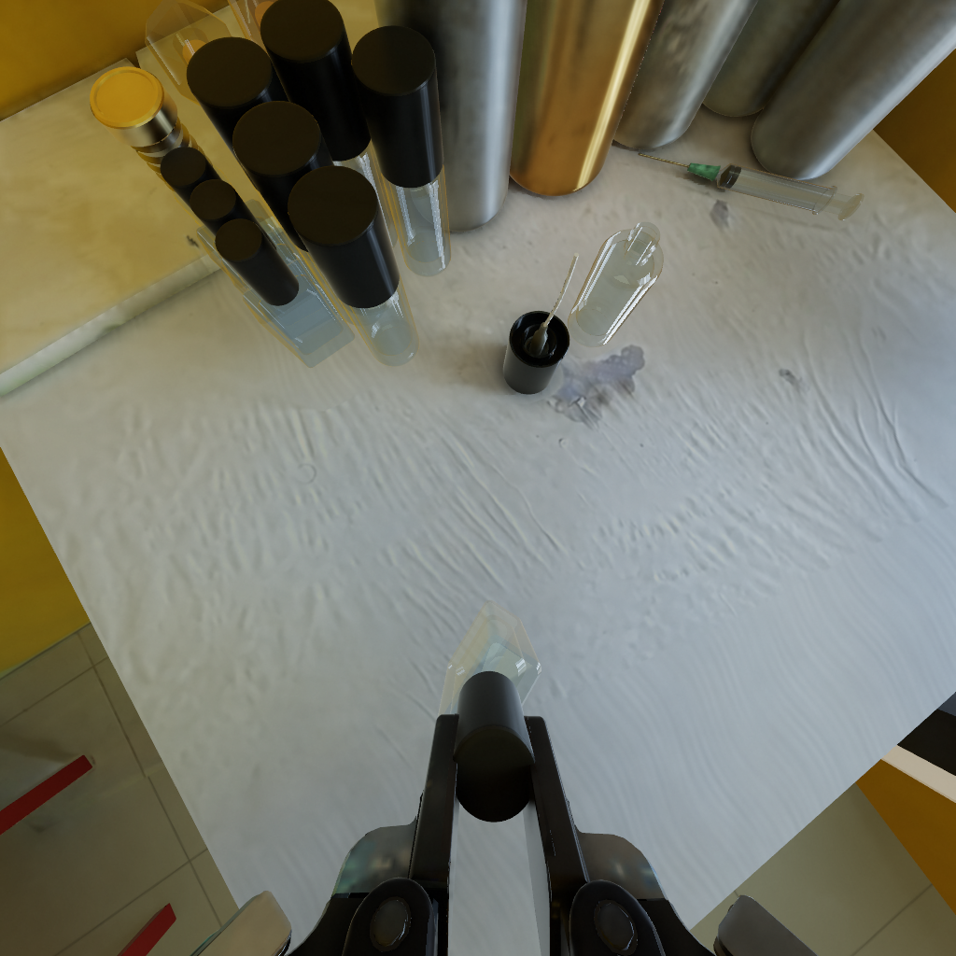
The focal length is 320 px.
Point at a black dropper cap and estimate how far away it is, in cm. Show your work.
Position in the image: (524, 367)
Edges: (519, 317), (566, 326)
Apparent size = √((566 − 519)² + (326 − 317)²) = 48 px
Actual size ≈ 2.6 cm
Depth = focal length × actual size / apparent size = 320 × 2.6 / 48 = 17.3 cm
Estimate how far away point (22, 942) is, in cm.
85.1
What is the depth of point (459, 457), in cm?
19.9
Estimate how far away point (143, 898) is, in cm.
86.7
